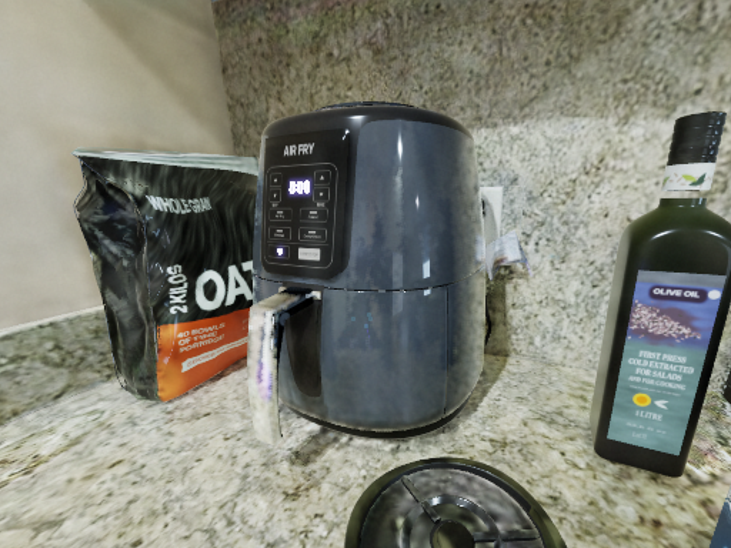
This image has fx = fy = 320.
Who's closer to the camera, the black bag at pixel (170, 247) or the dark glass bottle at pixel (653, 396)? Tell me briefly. The dark glass bottle.
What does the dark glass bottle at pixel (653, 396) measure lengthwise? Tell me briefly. It's 24.2 cm long.
